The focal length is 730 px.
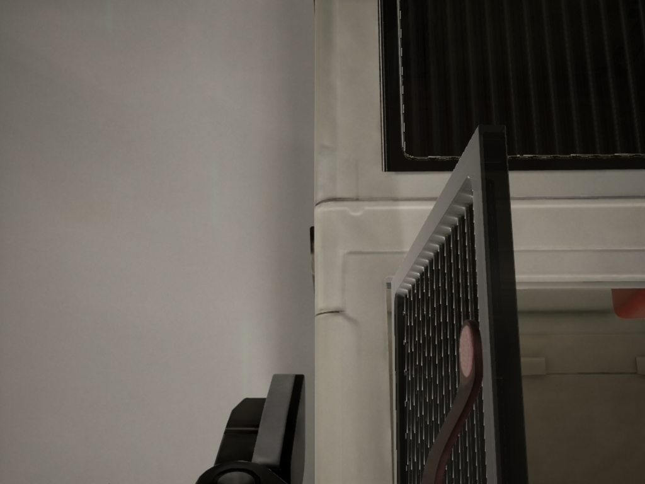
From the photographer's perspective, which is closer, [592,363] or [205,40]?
[592,363]

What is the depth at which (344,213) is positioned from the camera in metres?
0.40

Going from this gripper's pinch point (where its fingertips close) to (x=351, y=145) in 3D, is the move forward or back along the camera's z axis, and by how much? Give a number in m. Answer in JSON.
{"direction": "forward", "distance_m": 0.251}

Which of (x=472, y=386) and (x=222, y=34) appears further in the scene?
(x=222, y=34)

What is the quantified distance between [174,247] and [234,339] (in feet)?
0.36

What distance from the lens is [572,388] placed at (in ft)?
2.14

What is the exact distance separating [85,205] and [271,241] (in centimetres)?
19.1

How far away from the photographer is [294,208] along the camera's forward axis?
725 mm

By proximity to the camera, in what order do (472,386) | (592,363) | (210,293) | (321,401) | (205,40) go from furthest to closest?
1. (205,40)
2. (210,293)
3. (592,363)
4. (321,401)
5. (472,386)

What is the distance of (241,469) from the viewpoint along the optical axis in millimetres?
110

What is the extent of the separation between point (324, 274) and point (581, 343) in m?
0.36

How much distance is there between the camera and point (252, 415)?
13.7 cm

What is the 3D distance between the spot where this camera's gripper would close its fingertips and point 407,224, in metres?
0.24

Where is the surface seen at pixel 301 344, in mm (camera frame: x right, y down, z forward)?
(-20, 96, 687)

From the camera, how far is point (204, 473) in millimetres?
108

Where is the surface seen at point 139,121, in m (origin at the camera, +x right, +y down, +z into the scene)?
(-0.189, -0.124, 0.756)

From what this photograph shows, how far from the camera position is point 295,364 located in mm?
682

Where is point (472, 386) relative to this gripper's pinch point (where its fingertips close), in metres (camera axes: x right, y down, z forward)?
(0.000, 0.003, 0.027)

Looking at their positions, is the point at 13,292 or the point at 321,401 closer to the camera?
the point at 321,401

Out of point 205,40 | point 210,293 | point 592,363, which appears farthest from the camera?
point 205,40

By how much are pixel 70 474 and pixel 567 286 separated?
1.581ft

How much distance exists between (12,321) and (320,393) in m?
0.44

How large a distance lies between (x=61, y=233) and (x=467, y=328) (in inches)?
23.70

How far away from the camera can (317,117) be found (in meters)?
0.43

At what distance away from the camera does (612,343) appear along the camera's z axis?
662 millimetres

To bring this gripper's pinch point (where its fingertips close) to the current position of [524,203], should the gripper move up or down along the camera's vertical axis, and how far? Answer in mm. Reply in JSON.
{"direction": "up", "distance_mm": 55}

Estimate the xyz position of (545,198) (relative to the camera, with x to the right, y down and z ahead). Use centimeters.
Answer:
(12.3, -2.4, 40.3)
